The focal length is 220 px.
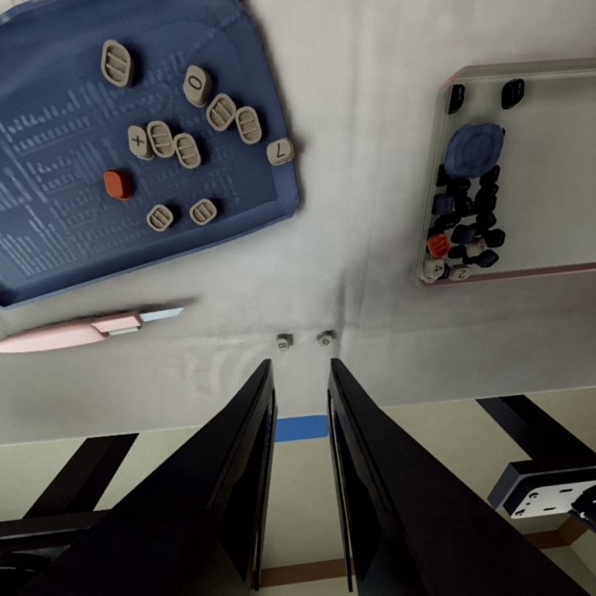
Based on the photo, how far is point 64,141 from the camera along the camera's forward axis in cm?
8.5

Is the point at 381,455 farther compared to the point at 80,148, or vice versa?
the point at 80,148

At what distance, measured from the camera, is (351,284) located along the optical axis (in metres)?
0.123

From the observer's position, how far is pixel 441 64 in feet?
0.282

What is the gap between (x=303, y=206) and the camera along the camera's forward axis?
0.341 feet

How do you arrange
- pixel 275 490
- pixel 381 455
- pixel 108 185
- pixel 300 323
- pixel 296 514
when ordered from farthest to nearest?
pixel 296 514 > pixel 275 490 > pixel 300 323 > pixel 108 185 > pixel 381 455

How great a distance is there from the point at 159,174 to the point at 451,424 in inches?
58.69

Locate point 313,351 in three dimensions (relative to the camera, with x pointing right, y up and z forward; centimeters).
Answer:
(1.0, -3.5, 14.1)

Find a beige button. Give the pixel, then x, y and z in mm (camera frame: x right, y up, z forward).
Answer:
[278,150], at (-8, 60, 87)

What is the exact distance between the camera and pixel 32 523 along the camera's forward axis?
214 mm

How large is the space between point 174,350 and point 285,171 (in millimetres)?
118

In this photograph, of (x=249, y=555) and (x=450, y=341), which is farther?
(x=450, y=341)

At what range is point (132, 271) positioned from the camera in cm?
10.2

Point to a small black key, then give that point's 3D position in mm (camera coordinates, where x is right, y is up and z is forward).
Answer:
[514,92], at (86, 82, 86)

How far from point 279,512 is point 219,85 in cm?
191.2

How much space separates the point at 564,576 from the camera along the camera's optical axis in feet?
0.087

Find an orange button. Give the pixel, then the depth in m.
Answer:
(112, 178), 0.088 m

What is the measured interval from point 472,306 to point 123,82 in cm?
19.9

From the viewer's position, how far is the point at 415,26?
8.1cm

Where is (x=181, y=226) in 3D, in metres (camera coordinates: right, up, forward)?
(-0.055, 0.034, 0.101)
